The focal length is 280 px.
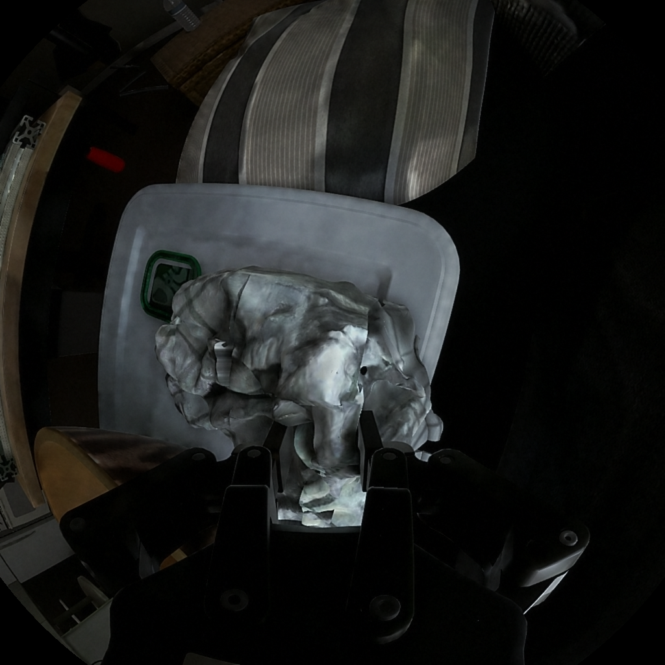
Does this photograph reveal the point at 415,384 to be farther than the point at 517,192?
No

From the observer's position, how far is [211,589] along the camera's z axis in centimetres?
3.2

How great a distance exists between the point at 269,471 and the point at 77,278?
165.1cm

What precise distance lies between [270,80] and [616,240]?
1.280 ft

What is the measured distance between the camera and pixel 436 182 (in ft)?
0.748

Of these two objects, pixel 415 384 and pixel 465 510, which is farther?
pixel 415 384

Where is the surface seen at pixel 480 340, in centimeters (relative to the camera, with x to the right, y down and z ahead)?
(18.9, 1.0, 32.8)

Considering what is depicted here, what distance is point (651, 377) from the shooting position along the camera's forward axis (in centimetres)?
10.2

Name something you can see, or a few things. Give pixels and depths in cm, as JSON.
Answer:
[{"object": "small green square", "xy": [174, 278], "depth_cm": 27.7}]

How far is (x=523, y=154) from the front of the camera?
293 millimetres

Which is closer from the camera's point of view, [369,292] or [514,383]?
[369,292]

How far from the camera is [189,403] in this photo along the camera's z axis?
26.7 centimetres

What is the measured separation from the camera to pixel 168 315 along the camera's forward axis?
0.277m

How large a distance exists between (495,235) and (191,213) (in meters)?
0.366

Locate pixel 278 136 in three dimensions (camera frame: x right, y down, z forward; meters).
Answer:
(-0.052, -0.192, 0.229)

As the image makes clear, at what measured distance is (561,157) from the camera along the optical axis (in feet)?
0.905

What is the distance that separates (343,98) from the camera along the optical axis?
0.653ft

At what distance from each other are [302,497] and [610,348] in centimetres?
24.3
